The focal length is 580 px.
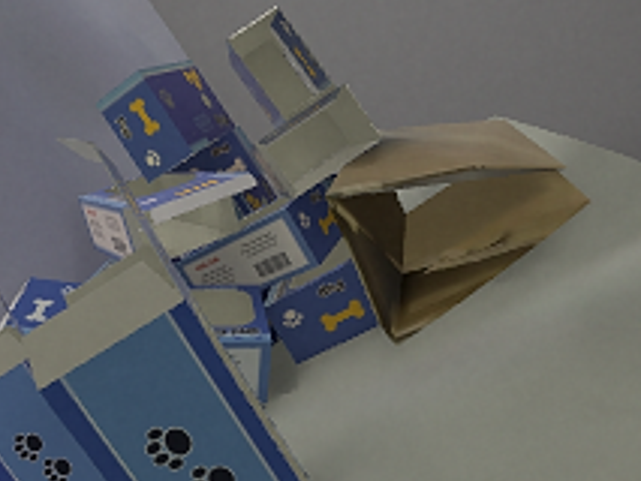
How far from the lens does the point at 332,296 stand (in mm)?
567

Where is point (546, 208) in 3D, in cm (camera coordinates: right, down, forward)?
(24.3, -3.5, 59.3)

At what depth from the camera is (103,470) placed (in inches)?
8.37

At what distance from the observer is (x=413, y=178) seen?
46.3 centimetres

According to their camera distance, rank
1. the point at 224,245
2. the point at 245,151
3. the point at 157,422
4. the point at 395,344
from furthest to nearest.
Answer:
the point at 245,151 → the point at 224,245 → the point at 395,344 → the point at 157,422

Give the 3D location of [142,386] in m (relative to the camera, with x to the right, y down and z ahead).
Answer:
(-0.069, 0.058, 0.215)

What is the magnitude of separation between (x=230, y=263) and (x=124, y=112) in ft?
0.697

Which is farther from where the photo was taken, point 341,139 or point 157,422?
point 341,139

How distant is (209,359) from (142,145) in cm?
47.4

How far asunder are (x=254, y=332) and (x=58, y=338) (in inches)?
12.56

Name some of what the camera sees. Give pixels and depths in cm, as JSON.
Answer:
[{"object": "open ended box", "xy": [341, 133], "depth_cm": 77.1}, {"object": "brown container", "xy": [449, 263], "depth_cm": 61.0}, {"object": "blue toy box", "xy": [185, 461], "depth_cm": 22.2}]

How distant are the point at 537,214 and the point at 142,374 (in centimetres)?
48.9

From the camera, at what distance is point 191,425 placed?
0.727ft

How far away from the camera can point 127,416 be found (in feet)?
0.703

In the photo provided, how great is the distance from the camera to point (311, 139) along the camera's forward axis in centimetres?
76.8

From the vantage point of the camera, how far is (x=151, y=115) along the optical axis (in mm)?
626

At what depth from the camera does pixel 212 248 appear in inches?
25.57

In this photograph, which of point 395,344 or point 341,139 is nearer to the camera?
point 395,344
